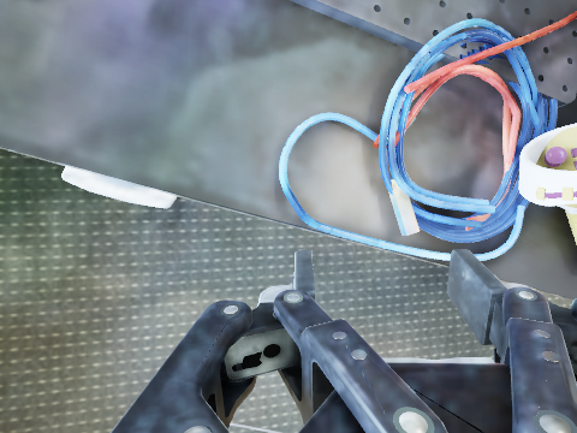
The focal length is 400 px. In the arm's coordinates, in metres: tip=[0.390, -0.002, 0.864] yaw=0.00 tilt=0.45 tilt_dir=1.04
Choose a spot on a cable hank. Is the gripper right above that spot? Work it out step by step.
Cable hank: pixel (441, 43)
Where the gripper would land: (237, 242)
Gap right in the picture ≈ 0.097 m
Gap up in the picture ≈ 0.155 m
Picture right, in the arm's axes = (cos(yaw), sin(yaw)) = (cos(0.00), sin(0.00)) = (1.000, 0.000)
Picture up, in the arm's axes = (-sin(yaw), cos(yaw)) = (0.000, 1.000)
Move = gap right × picture right + gap up × picture up = 0.097 × (1.000, 0.000) + 0.155 × (0.000, 1.000) = (0.097, 0.155) m
Target = tip + move = (0.390, -0.002) + (0.097, 0.155) = (0.487, 0.153) m
Distance to move = √(0.097² + 0.155²) = 0.183 m
Lined up (within 0.02 m)? 0.183 ≥ 0.02, so no
